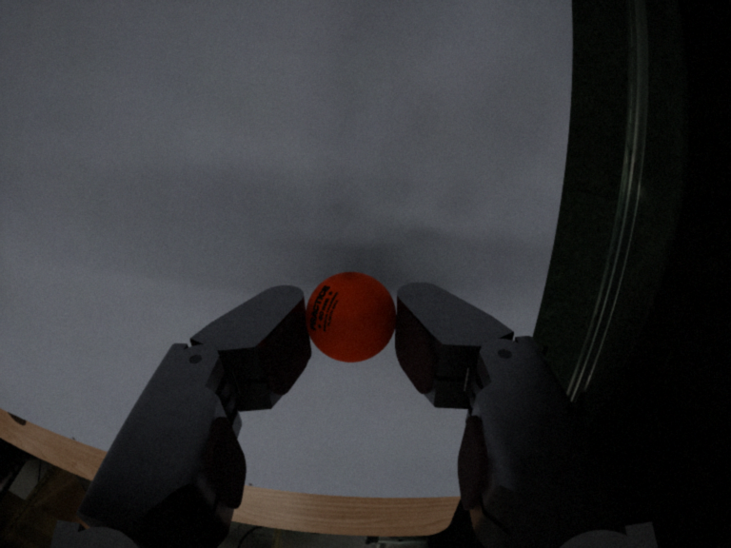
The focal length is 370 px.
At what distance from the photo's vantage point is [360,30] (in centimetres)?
16.9

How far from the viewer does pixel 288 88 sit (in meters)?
0.179

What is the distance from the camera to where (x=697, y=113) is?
685 mm

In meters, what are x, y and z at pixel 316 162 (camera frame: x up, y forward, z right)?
(0.061, 0.193, -0.027)

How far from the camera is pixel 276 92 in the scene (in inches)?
7.08

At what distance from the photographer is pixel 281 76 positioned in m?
0.177

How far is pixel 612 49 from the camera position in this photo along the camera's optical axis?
0.722 metres

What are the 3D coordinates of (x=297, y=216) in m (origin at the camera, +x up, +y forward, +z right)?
(0.032, 0.203, -0.038)

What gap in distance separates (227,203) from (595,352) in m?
1.146

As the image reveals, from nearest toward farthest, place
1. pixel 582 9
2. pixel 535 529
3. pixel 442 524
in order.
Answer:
pixel 535 529
pixel 442 524
pixel 582 9

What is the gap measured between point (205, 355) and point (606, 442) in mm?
1356

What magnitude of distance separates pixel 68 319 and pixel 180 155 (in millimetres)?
173

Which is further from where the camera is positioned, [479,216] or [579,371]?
[579,371]

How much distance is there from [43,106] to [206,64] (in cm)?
14.2

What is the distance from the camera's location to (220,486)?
0.086 meters

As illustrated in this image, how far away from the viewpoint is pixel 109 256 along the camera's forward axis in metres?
0.210

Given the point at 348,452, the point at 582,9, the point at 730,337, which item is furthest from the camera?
the point at 582,9

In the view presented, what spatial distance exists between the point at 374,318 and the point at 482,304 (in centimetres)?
10.3

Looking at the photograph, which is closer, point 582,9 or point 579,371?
point 582,9

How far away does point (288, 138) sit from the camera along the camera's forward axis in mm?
188

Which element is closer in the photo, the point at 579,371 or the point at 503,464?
the point at 503,464

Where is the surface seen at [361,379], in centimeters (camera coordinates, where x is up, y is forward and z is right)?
(-7.0, 23.7, -0.3)

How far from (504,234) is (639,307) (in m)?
1.130
